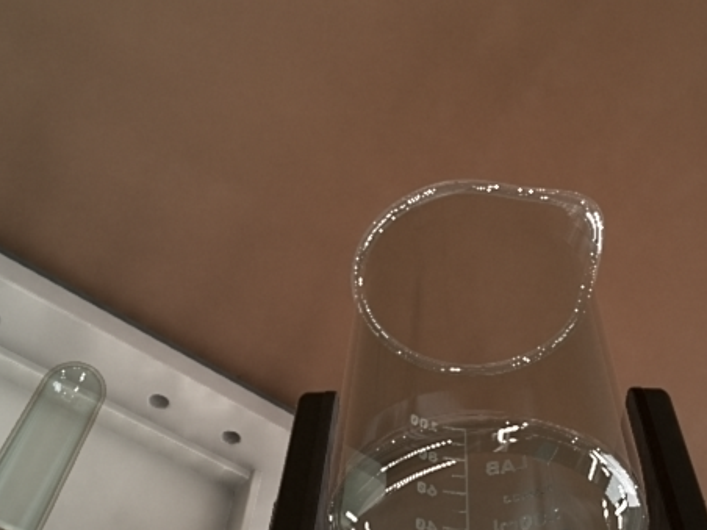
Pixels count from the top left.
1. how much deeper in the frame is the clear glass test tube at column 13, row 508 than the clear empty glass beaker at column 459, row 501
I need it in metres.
0.089 m
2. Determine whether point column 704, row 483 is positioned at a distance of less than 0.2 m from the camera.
no
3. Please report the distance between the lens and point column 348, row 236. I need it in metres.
0.222 m
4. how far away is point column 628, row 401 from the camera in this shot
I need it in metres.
0.121 m
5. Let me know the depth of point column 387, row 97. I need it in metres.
0.196 m
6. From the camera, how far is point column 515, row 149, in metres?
0.201 m
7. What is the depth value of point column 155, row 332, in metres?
0.249 m
